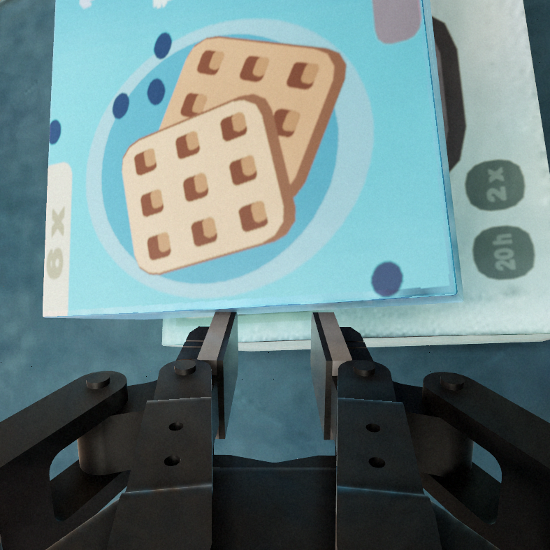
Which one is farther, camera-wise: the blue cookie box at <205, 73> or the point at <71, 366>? It's the point at <71, 366>.
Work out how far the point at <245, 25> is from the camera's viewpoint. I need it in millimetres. Depth: 146 millimetres.
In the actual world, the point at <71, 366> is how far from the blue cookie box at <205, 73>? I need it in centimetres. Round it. Estimated: 27 centimetres.
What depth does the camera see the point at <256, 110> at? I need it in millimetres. Looks like 142 millimetres.
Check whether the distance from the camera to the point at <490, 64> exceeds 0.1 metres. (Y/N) Y
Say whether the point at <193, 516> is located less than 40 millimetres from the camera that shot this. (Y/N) N
